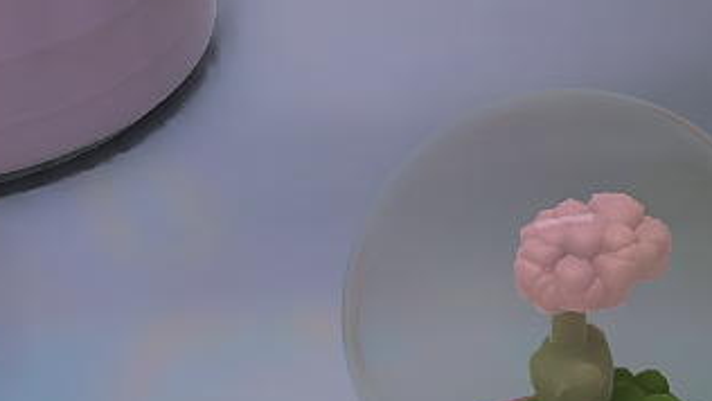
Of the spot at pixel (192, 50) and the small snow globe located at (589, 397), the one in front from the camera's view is the small snow globe located at (589, 397).
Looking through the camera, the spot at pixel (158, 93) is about 0.521 m away.
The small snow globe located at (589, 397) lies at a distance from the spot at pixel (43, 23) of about 0.138 m.
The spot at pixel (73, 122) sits 0.510 m from the camera.
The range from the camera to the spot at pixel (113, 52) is 0.511 m.
